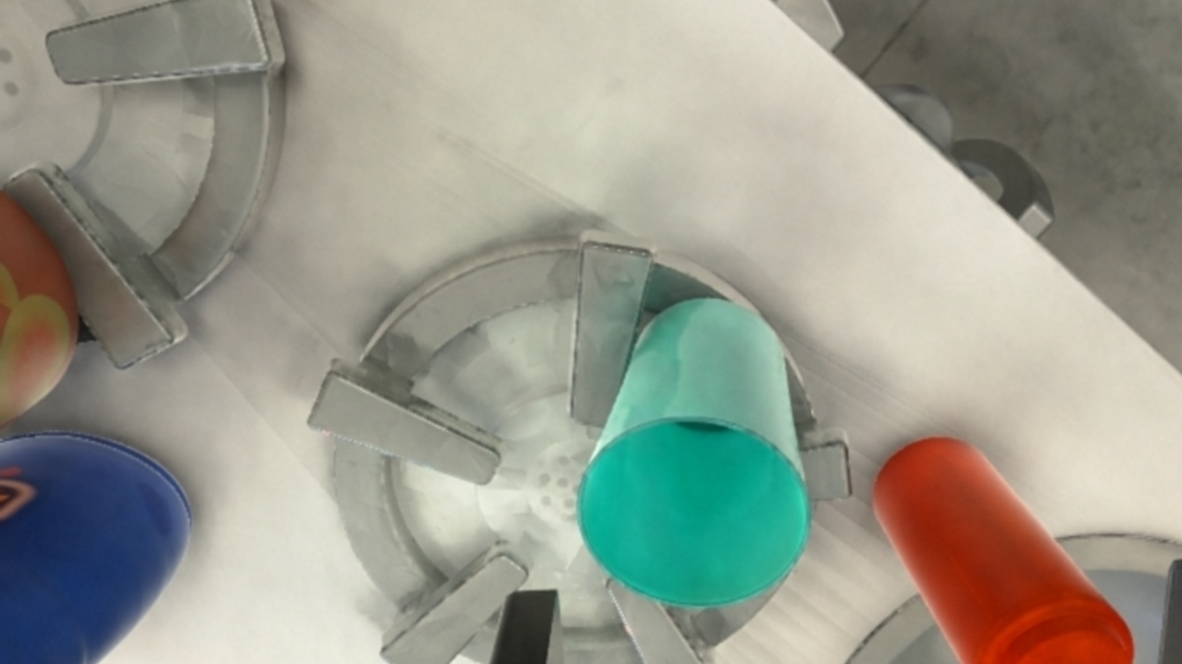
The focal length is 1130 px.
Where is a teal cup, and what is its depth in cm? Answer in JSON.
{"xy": [670, 490], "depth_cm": 27.5}
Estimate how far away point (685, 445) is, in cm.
29.2
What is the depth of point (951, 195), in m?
0.287
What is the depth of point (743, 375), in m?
0.244
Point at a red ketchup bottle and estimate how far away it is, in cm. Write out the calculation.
Position in the image: (924, 490)
Edges: (915, 583), (1029, 508)
Span in the image = sqrt((1029 - 915)^2 + (583 - 508)^2) = 136 px
True span ≈ 3.4 cm
Depth = focal length * true span / span in the image = 1130 * 3.4 / 136 = 28.2 cm
